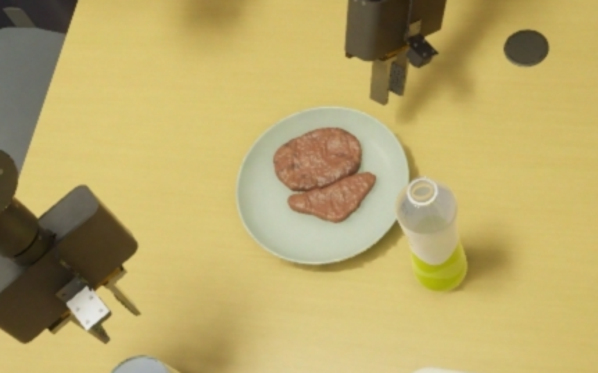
Prompt: What's the range from the camera to the brown triangular food slice near (343, 193)?
(a) 0.7 metres
(b) 1.2 metres
Response: b

Prompt: Based on this photo, what's the distance between the brown oval food slice near (297, 155) and the tea bottle near (446, 257)?
(a) 0.3 metres
(b) 0.1 metres
Response: a

Prompt: Work out how far the pale green plate near (274, 221) is from point (398, 11).
(a) 0.2 metres
(b) 0.3 metres
Response: b

